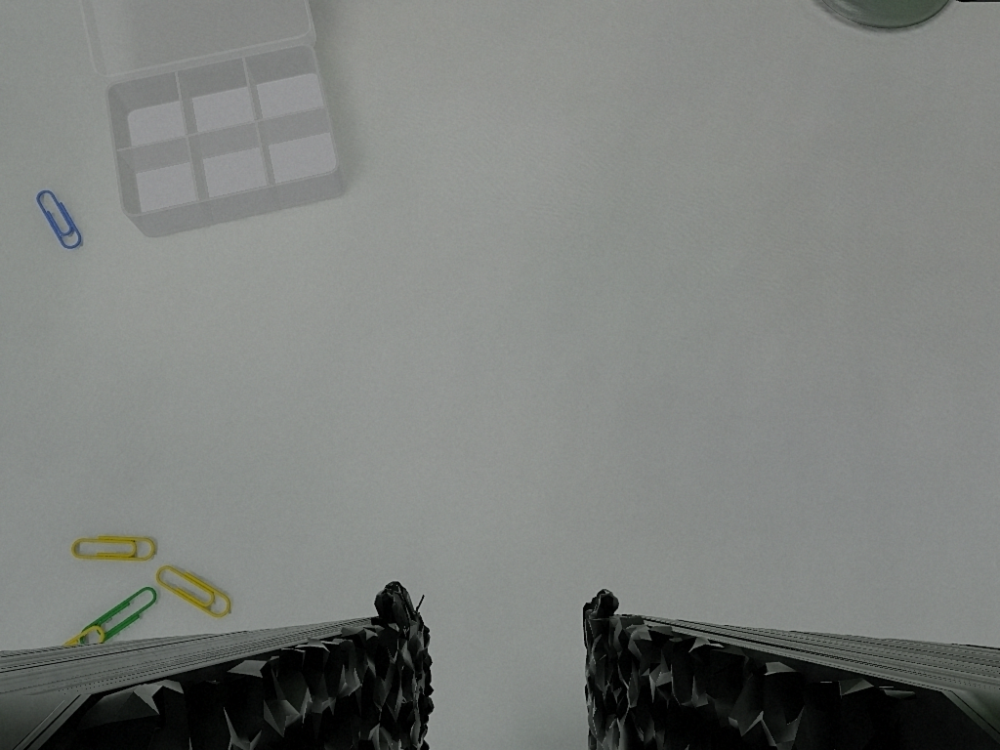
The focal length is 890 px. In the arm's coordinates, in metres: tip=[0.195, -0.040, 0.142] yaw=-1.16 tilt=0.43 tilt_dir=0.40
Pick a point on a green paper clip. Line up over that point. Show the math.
Green paper clip: pixel (120, 627)
Spot straight below the gripper: (497, 647)
Offset right in the picture ≈ -0.124 m
Offset up in the picture ≈ 0.006 m
Picture right, in the arm's axes = (cos(yaw), sin(yaw)) = (cos(-1.16), sin(-1.16)) = (0.399, -0.917)
Picture up, in the arm's axes = (-sin(yaw), cos(yaw)) = (0.917, 0.399)
Move = offset right * picture right + offset up * picture up = -0.124 * (0.399, -0.917) + 0.006 * (0.917, 0.399) = (-0.044, 0.116) m
New position = tip + move = (0.195, -0.040) + (-0.044, 0.116) = (0.151, 0.076) m
Length of the move = sqrt((-0.044)^2 + 0.116^2) = 0.124 m
Lined up before moving (within 0.02 m)? 0.124 >= 0.02, so no
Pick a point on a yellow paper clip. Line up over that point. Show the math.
Yellow paper clip: pixel (127, 540)
Spot straight below the gripper: (497, 647)
Offset right in the picture ≈ -0.125 m
Offset up in the picture ≈ 0.034 m
Picture right, in the arm's axes = (cos(yaw), sin(yaw)) = (cos(-1.16), sin(-1.16)) = (0.399, -0.917)
Picture up, in the arm's axes = (-sin(yaw), cos(yaw)) = (0.917, 0.399)
Move = offset right * picture right + offset up * picture up = -0.125 * (0.399, -0.917) + 0.034 * (0.917, 0.399) = (-0.019, 0.128) m
New position = tip + move = (0.195, -0.040) + (-0.019, 0.128) = (0.176, 0.088) m
Length of the move = sqrt((-0.019)^2 + 0.128^2) = 0.129 m
Lined up before moving (within 0.02 m)? 0.129 >= 0.02, so no
